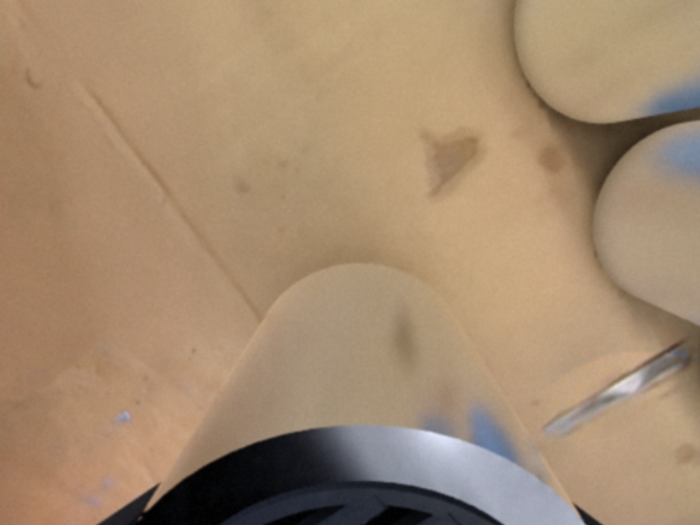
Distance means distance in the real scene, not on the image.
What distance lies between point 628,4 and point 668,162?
7.4 centimetres

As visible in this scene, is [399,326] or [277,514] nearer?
[277,514]

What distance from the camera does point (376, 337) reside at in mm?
95

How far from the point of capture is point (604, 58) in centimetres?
14.1

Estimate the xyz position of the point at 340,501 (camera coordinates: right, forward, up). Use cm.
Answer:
(-0.1, 6.3, -3.4)

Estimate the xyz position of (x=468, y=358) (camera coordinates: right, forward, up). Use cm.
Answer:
(2.8, 10.3, -2.2)

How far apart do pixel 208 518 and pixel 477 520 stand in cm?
3.9

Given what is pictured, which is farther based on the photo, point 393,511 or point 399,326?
point 399,326

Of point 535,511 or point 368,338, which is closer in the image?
point 535,511

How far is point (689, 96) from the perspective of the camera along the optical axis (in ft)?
0.43

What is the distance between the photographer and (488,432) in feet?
0.22

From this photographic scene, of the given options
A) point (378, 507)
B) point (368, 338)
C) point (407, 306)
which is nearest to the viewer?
point (378, 507)

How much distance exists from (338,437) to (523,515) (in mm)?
30

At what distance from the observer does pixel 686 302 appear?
0.16 m

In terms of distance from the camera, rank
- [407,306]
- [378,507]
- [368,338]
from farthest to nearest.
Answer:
[407,306], [368,338], [378,507]

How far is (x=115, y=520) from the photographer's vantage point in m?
0.08

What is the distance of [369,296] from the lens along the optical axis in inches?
4.90

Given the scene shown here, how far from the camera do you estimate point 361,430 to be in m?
0.06

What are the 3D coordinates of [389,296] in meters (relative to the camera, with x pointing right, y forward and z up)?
(0.011, 0.127, -0.010)

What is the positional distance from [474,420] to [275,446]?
3.1 centimetres

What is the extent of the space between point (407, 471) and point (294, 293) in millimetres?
92

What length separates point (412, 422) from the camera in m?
0.06
